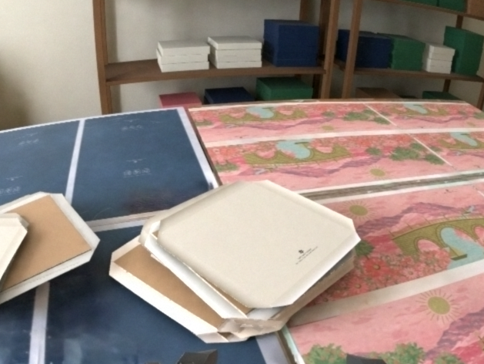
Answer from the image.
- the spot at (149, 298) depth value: 468 millimetres
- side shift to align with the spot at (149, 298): 154 millimetres left
